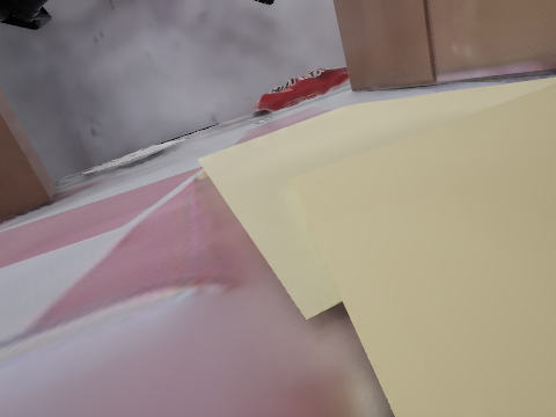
Estimate the camera's range to pixel 481,143.
6.1 centimetres.

What's the depth of pixel 544,125 in this frame?
5.8 centimetres.

Order pixel 415,196 and pixel 520,52 by distance to the camera: which is closest?
Pixel 415,196.

Between pixel 329,156 and pixel 487,68, how much farther out is the latter?
6.5 centimetres.

Quick one: depth of pixel 443,14?
18.6 centimetres.

